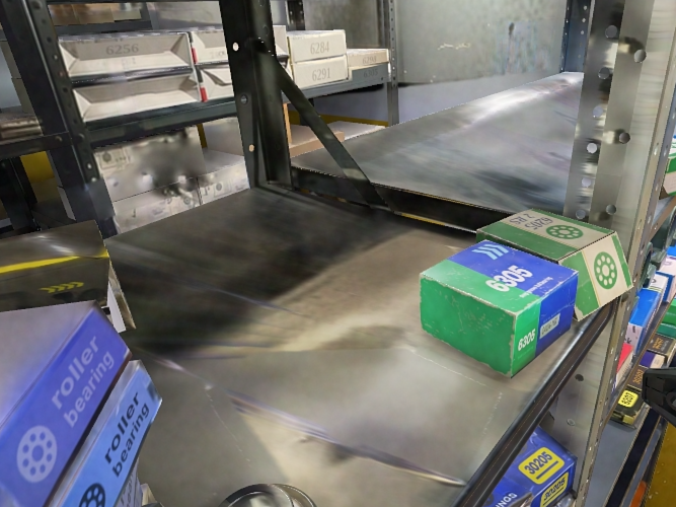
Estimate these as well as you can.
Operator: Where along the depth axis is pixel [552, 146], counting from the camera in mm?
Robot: 628 millimeters
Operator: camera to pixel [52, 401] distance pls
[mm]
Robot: 139 millimeters
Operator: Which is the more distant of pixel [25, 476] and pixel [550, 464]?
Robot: Pixel [550, 464]
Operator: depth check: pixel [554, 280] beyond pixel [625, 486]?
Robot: No
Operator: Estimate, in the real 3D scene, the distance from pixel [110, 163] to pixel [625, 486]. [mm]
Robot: 1190 millimeters
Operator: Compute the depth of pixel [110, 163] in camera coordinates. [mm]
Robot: 1042 millimeters
